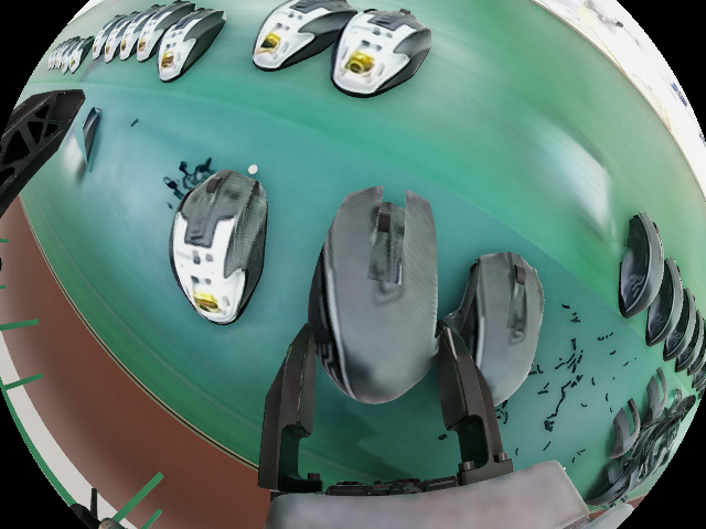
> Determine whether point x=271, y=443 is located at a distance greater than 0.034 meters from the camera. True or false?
true
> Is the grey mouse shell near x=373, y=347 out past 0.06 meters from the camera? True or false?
true
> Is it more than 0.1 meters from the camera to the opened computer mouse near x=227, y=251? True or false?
true
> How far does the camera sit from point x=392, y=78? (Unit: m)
0.164
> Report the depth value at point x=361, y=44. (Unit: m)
0.148
